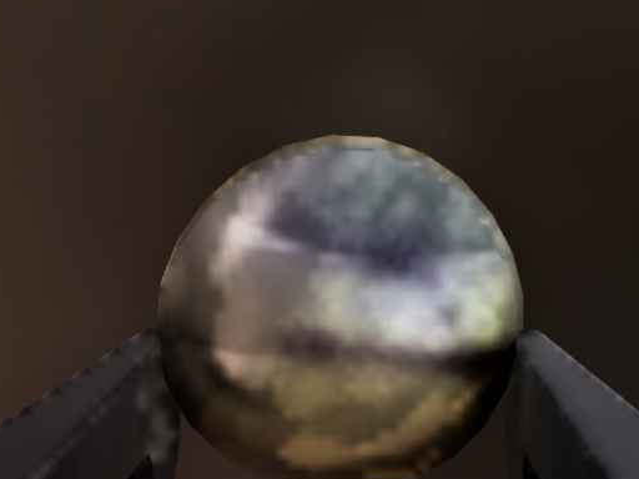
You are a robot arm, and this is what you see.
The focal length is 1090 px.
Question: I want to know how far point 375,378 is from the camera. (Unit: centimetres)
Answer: Approx. 11.2 centimeters.

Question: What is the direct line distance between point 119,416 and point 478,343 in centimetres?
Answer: Approx. 3.8 centimeters.

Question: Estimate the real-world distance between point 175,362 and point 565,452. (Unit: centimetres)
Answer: Approx. 4.5 centimeters.

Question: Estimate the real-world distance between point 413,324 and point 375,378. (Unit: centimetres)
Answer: Approx. 0.7 centimeters.

